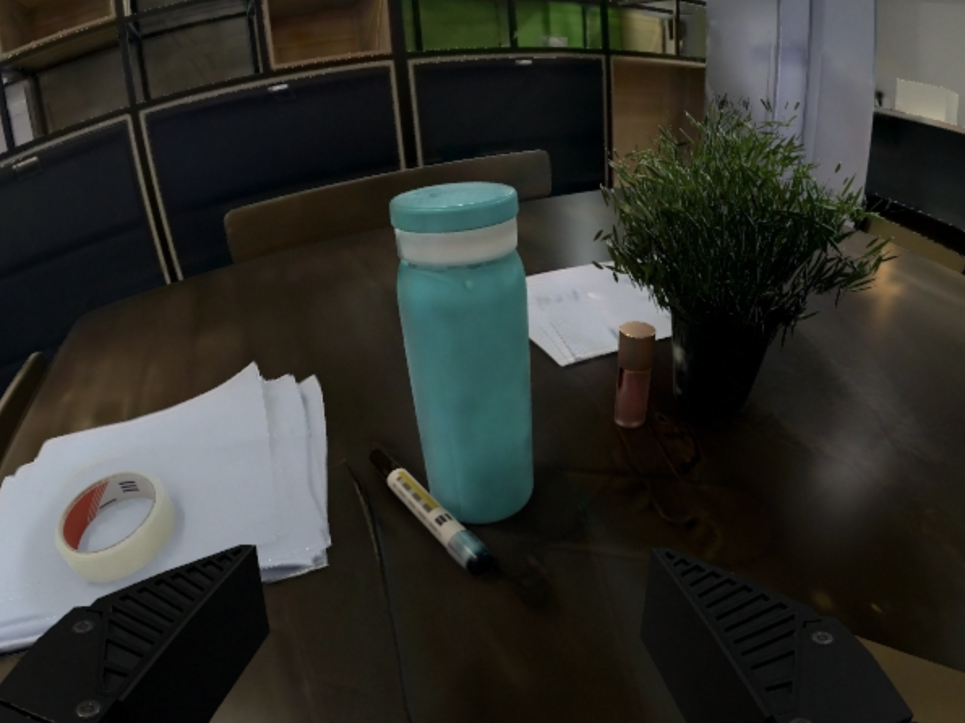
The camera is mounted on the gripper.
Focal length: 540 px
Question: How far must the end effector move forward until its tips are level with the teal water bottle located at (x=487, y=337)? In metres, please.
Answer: 0.122

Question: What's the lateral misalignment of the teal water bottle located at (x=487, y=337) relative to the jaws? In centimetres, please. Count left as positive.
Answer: -1.2

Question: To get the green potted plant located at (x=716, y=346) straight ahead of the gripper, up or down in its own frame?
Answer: up

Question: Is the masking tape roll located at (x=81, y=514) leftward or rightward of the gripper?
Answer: left

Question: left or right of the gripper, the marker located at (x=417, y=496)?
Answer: left

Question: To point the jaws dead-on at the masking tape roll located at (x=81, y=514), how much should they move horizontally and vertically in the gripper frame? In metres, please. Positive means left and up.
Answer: 0.292, -0.068

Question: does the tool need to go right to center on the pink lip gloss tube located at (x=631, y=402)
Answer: yes

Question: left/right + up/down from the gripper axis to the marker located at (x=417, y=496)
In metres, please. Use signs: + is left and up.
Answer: 0.031, -0.043

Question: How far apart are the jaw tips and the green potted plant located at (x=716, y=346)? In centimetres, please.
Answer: 28.9

